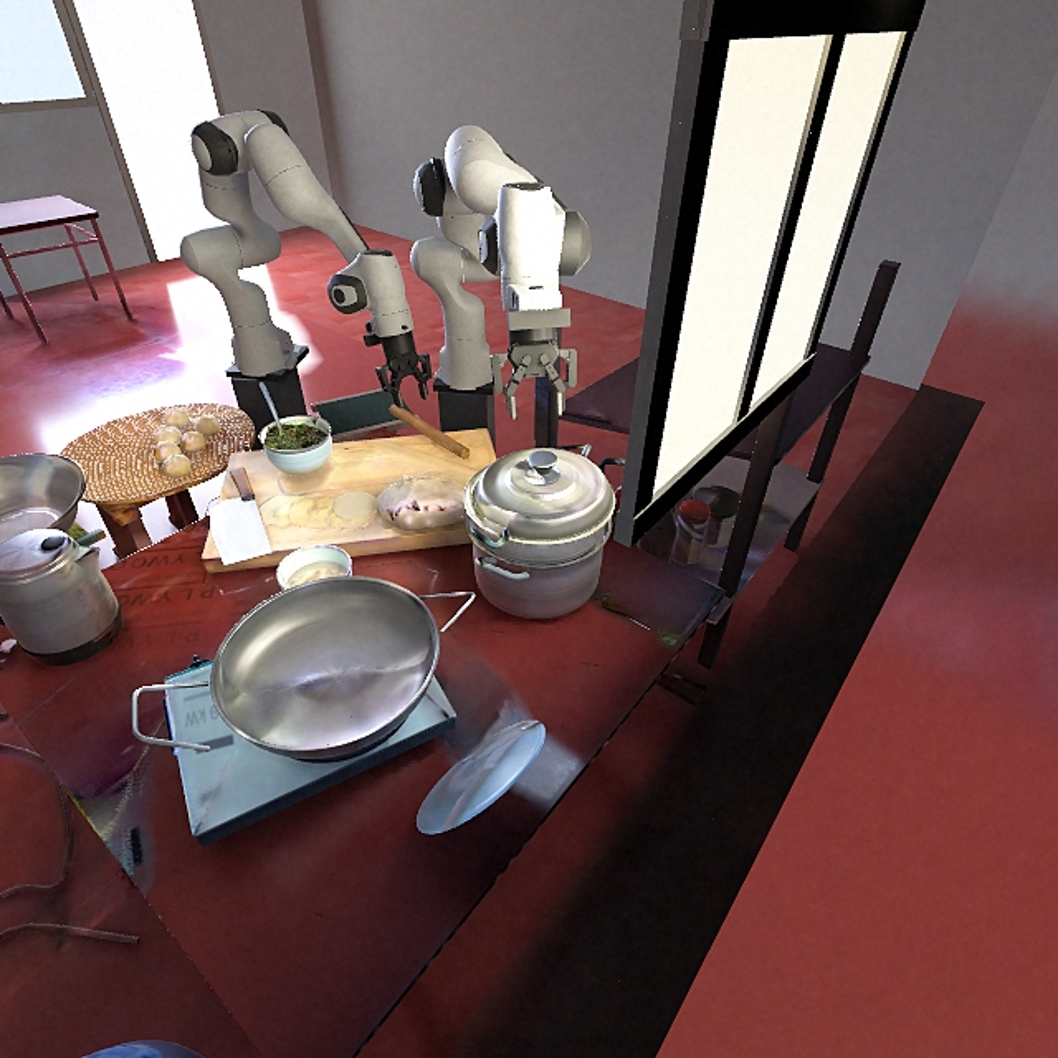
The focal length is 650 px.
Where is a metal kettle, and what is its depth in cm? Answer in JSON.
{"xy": [78, 600], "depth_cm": 102.1}
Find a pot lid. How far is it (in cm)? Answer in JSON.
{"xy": [552, 506], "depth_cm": 104.8}
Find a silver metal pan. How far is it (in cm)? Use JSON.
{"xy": [367, 653], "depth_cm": 97.5}
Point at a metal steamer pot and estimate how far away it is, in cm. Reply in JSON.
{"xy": [567, 549], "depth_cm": 105.6}
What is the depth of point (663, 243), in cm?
52.5
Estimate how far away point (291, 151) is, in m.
1.37
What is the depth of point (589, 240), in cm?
105.4
